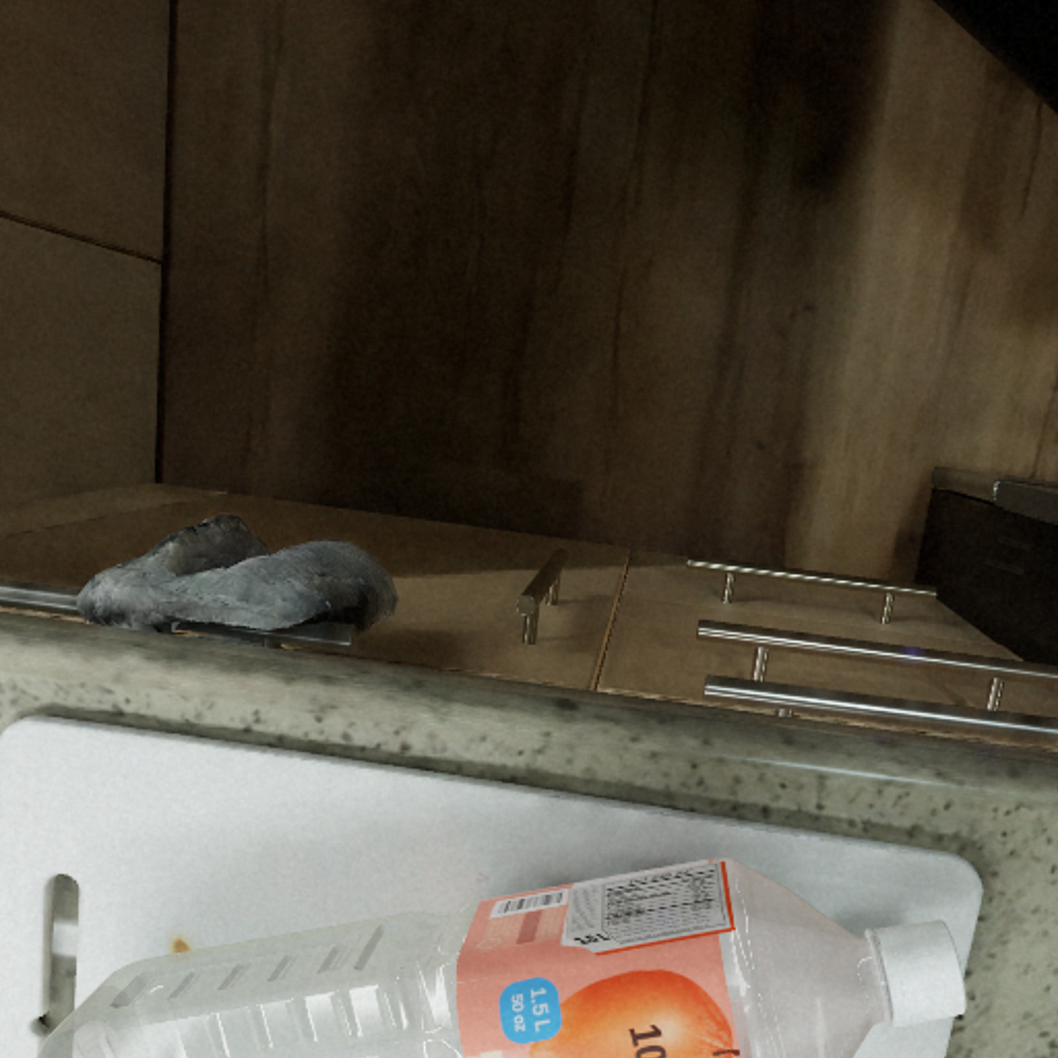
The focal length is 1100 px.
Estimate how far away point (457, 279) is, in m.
1.175
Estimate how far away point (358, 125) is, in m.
1.143
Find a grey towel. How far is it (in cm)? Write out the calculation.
Pixel: (313, 573)
Opposite edges: (99, 574), (387, 574)
Span in pixels = 387 - 99 = 288 px
Physical span ≈ 14.3 cm
Distance from the camera = focal length · physical span / span in pixels = 1100 · 14.3 / 288 = 54.6 cm
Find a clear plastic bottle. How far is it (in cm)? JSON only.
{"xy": [649, 992], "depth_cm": 33.4}
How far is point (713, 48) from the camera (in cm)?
112.0
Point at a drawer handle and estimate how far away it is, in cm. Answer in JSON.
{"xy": [972, 724], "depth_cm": 48.5}
